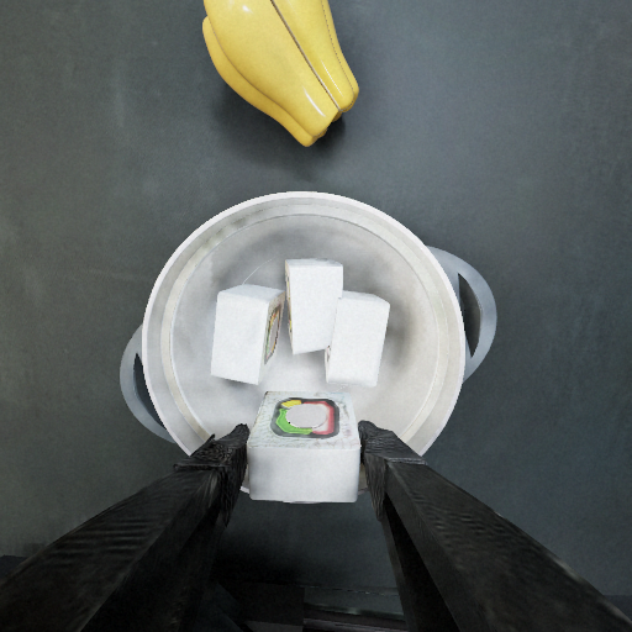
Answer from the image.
> what is distance between the white rectangular block seen at (312, 438) and pixel (337, 246)
(Unit: centimetres)
9.4
> Does the gap between the lens and the yellow toy bell pepper seen at (267, 80) exceed 6 cm?
yes
> Say the depth of the white rectangular block seen at (312, 438). (Unit: centimetres)
9.7
